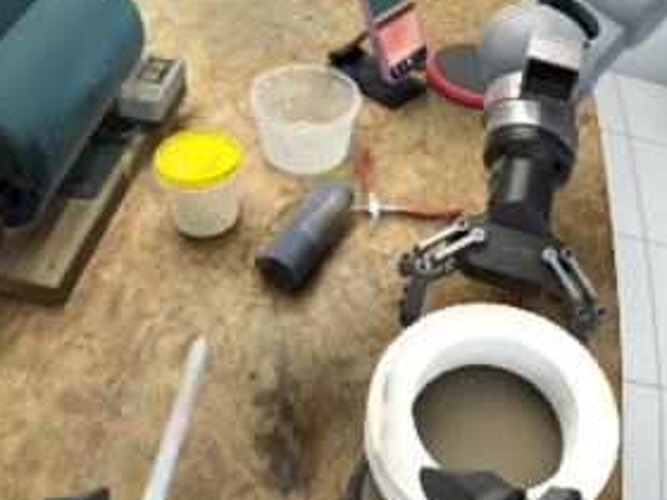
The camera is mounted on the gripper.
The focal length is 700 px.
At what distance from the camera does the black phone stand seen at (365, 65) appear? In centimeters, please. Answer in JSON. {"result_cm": 82.5}
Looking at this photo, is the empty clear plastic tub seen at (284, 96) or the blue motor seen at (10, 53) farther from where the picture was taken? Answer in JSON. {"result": "empty clear plastic tub"}
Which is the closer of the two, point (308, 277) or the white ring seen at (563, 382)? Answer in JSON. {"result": "white ring seen at (563, 382)"}
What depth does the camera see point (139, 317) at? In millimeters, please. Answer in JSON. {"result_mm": 578}
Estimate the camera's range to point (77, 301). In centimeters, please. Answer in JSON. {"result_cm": 58.7}
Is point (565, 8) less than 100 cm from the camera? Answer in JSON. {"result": true}
